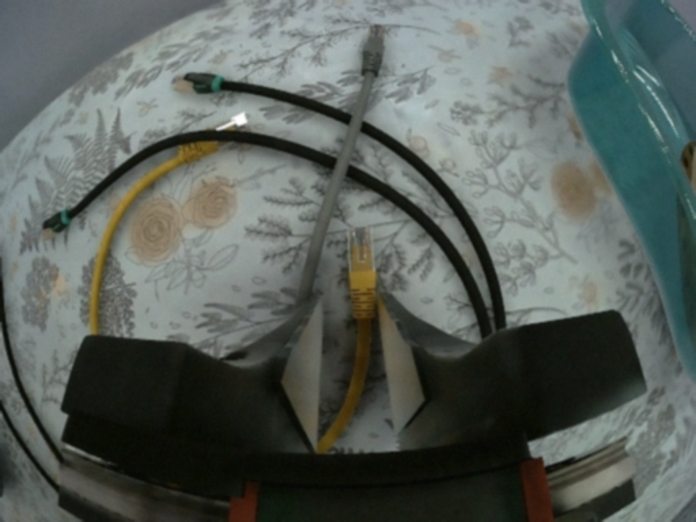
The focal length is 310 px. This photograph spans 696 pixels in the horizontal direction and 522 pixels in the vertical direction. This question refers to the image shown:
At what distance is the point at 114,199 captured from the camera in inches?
6.19

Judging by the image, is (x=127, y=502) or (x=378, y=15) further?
(x=378, y=15)

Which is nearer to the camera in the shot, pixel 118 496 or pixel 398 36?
pixel 118 496

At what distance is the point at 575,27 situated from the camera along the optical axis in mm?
169

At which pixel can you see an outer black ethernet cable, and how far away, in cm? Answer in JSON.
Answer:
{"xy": [397, 146], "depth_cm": 15.1}

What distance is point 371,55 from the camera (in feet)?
0.503

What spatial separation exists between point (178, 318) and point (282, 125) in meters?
0.123

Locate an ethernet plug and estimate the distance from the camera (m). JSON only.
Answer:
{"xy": [182, 84], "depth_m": 0.155}

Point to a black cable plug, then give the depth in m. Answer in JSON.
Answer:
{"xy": [59, 222], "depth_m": 0.146}

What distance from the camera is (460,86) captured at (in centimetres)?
16.2

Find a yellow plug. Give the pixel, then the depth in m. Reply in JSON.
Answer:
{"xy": [359, 284], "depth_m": 0.143}

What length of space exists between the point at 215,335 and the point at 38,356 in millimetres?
185

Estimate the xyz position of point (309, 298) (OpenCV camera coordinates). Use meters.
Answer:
(-0.018, 0.017, 0.138)

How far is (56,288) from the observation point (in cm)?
15.3

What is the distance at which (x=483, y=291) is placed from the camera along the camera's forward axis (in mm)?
152

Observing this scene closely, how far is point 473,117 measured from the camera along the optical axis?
16.0 centimetres

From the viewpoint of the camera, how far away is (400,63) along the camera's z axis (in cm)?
16.3

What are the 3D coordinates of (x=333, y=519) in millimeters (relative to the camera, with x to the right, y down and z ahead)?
(-1, 22, 20)

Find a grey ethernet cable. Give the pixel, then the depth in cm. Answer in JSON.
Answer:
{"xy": [335, 188], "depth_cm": 13.8}

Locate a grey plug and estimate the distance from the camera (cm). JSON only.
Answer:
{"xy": [374, 61], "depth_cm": 15.3}

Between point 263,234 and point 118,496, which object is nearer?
point 118,496

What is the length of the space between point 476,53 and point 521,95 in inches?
1.67

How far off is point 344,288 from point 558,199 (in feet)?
0.464
